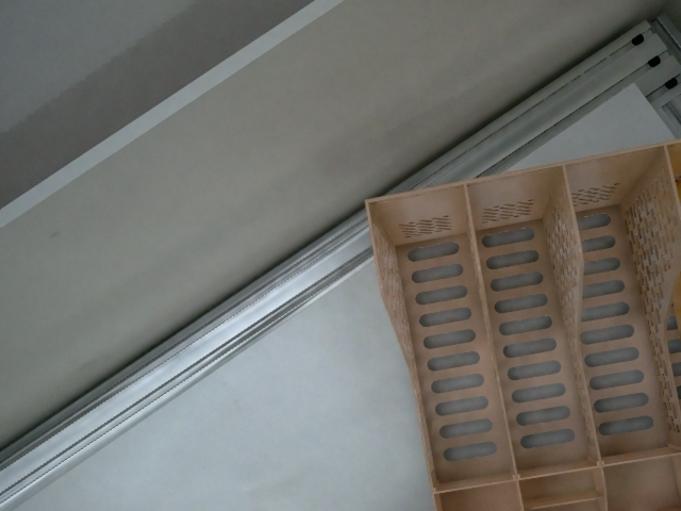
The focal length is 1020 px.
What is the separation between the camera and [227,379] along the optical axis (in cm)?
110.8

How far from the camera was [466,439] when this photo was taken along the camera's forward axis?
105.5 cm

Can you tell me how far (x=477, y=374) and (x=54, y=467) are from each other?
47.9 centimetres

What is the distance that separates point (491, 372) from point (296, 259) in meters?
0.246

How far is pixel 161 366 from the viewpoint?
113.2 cm

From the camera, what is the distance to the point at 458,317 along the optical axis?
42.69 inches

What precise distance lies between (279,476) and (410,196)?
398 mm

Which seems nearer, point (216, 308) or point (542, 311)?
point (542, 311)

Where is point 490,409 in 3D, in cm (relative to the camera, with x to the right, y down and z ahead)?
(15.5, 15.9, 105.6)

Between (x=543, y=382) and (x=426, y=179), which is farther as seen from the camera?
(x=426, y=179)

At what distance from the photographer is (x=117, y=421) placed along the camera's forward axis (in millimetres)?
1140

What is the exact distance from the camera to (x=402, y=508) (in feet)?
3.500

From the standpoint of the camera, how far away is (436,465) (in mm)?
1056

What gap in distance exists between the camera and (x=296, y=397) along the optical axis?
109.6 centimetres

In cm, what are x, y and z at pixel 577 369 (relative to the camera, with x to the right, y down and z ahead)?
(23.7, 11.4, 101.9)

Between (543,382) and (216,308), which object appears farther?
(216,308)

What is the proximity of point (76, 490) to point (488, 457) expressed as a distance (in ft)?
1.473
